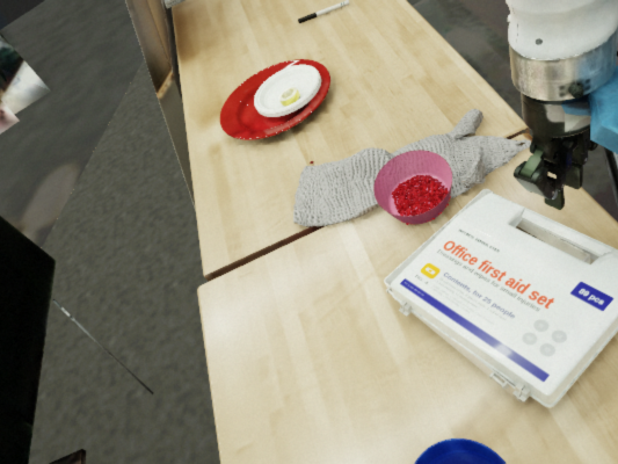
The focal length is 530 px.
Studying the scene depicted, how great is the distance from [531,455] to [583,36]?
41.6 cm

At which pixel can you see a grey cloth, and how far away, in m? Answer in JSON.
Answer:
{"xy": [322, 204], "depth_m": 0.887}

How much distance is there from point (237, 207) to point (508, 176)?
1.573 ft

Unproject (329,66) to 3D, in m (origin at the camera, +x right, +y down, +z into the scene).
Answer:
(0.046, -0.369, 1.184)

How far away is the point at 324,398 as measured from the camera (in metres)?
0.69

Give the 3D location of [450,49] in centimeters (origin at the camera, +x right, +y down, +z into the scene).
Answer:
(28.2, -36.4, 106.0)

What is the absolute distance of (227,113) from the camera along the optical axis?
1.18 metres

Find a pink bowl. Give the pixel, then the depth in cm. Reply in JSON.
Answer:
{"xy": [431, 164], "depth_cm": 82.9}

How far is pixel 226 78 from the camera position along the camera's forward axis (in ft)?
4.36

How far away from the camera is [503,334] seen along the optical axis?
58.6 centimetres

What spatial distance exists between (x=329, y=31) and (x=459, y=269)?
831 mm

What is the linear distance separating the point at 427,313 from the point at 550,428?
176mm

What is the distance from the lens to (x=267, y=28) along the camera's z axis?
4.649ft

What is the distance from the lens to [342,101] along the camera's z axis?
1.08 metres

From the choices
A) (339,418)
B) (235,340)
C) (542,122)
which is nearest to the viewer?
(542,122)

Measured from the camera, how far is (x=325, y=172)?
90.5 centimetres

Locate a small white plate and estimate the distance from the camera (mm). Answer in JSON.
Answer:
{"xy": [269, 92], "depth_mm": 1175}

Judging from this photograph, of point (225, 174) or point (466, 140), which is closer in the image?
point (466, 140)

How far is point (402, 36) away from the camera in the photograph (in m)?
1.15
